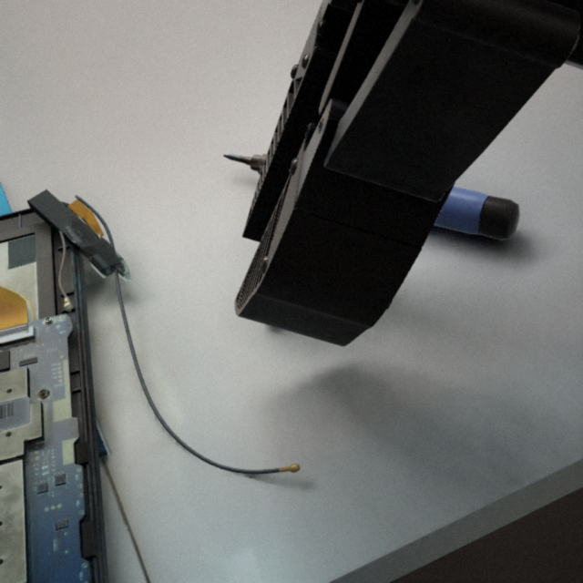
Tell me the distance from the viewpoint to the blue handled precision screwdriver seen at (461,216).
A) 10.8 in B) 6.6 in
A
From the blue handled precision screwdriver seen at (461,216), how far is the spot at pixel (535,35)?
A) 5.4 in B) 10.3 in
A
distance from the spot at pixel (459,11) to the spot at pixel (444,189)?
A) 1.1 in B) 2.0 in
B
